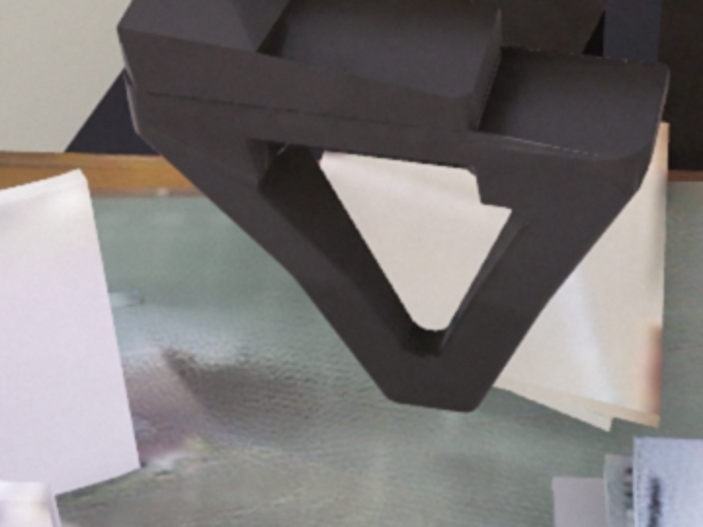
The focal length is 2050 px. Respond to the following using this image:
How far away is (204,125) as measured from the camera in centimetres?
25.9

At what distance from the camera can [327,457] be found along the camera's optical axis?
326 millimetres

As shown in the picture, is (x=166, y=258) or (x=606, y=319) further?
(x=166, y=258)

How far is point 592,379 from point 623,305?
0.02m

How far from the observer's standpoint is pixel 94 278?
0.30m

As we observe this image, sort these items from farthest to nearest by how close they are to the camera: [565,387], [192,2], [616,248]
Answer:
[616,248]
[565,387]
[192,2]

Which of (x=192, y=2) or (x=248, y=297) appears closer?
(x=192, y=2)

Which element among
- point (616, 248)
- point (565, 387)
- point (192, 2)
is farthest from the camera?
point (616, 248)

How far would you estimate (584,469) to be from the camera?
32.2 centimetres

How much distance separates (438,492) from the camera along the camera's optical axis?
31.9 centimetres

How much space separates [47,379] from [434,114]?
0.09 metres

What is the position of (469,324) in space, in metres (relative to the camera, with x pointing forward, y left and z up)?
(0.295, -0.017, -0.009)

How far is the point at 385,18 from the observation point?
25.9cm

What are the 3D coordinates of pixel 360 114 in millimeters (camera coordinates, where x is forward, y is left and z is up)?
(252, -1, 18)

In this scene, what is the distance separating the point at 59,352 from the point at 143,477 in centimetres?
3.1

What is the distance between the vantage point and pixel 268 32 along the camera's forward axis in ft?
0.83

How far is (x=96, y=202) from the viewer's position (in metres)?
0.37

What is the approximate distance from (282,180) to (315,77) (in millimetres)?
31

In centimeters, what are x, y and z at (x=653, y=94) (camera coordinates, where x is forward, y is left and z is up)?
(25.5, -3.8, 2.1)

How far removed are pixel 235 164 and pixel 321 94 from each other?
0.02 metres

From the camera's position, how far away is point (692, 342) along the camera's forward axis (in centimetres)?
34.1

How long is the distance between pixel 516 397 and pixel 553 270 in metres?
0.06
